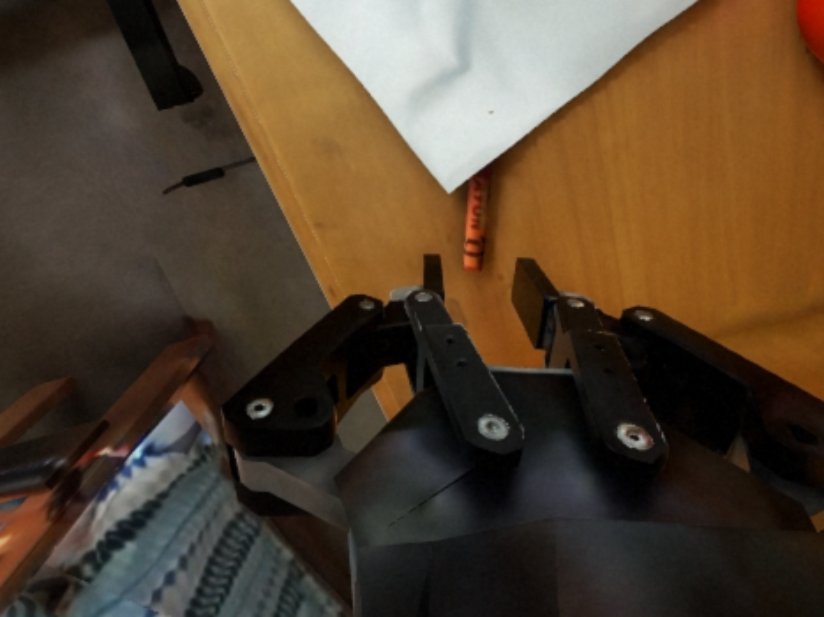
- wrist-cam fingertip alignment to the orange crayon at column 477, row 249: Right: 0.1 inches, then up: 0.2 inches
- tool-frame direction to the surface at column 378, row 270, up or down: Down
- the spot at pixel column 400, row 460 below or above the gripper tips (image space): Below
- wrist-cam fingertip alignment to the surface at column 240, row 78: Left: 4.1 inches, then up: 3.2 inches
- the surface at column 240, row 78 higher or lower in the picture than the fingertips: Higher
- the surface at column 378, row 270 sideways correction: Left: 1.8 inches
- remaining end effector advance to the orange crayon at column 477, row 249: 0.7 inches
